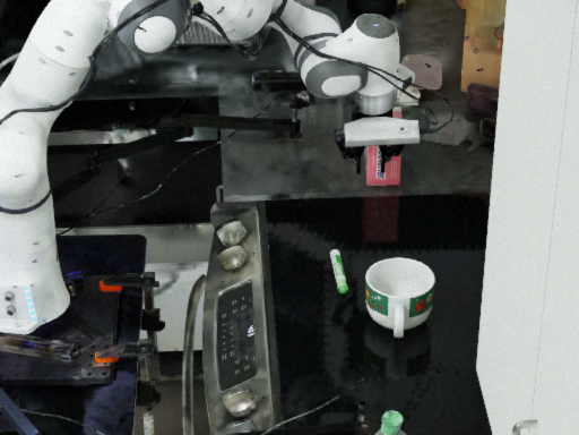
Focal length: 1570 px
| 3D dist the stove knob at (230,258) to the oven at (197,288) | 0.2 m. |
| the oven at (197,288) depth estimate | 3.2 m. |
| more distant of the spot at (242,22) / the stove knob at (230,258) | The stove knob at (230,258). |
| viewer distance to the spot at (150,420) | 2.8 m. |
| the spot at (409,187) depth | 3.2 m. |
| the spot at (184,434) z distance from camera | 2.8 m. |
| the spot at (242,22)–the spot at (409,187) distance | 0.7 m. |
